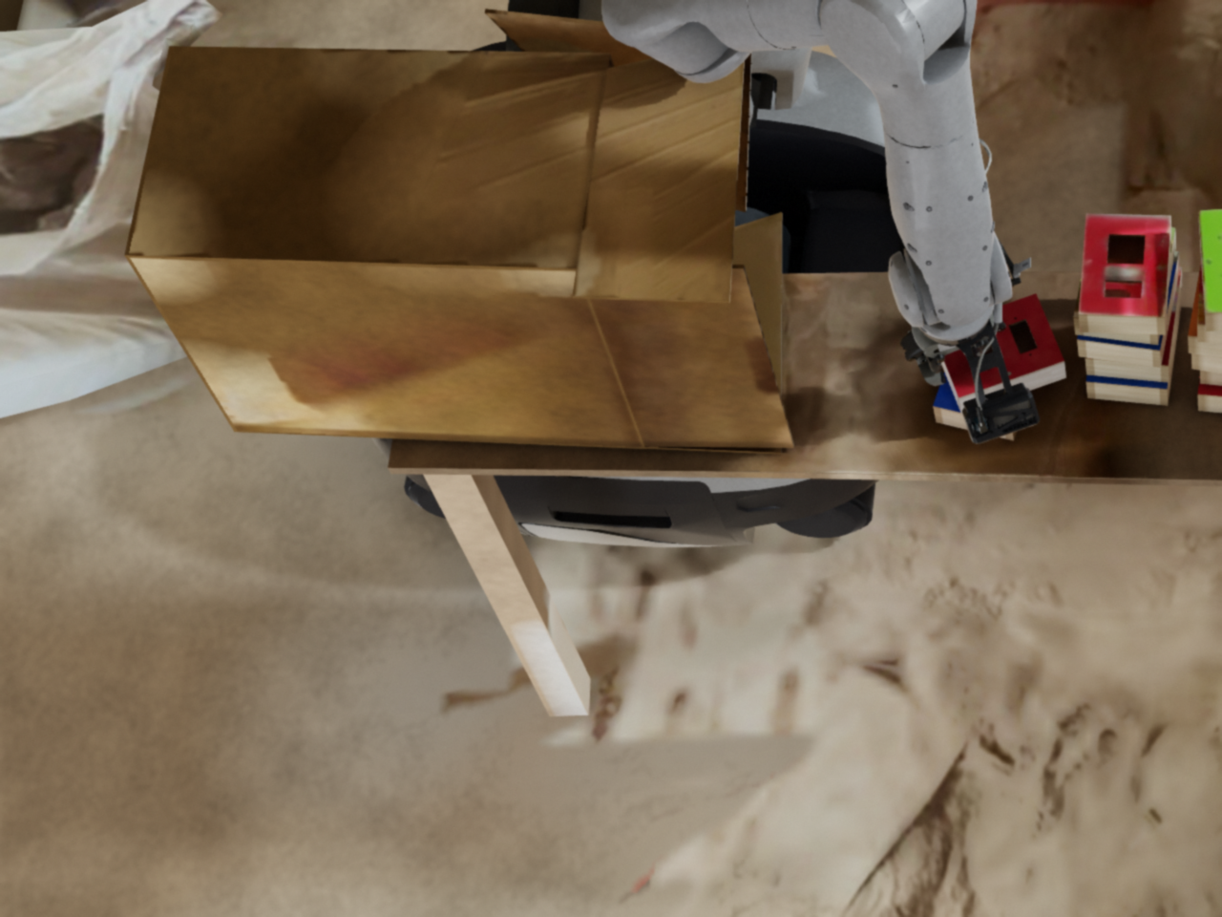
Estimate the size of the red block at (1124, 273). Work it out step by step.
Physical size ≈ 11.7 cm
Edges: (1121, 333), (1128, 215)
Size in the image = √((1128 - 1121)² + (333 - 215)²) = 118 px
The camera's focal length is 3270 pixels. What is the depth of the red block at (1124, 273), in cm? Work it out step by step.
Depth = focal length × physical size / size in the image = 3270 × 11.7 / 118 = 324.2 cm
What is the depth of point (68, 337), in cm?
425.9
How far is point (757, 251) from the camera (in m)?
3.439
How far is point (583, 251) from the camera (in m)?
3.028
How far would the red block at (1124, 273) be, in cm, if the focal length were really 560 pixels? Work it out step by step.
Depth = focal length × physical size / size in the image = 560 × 11.7 / 118 = 55.5 cm
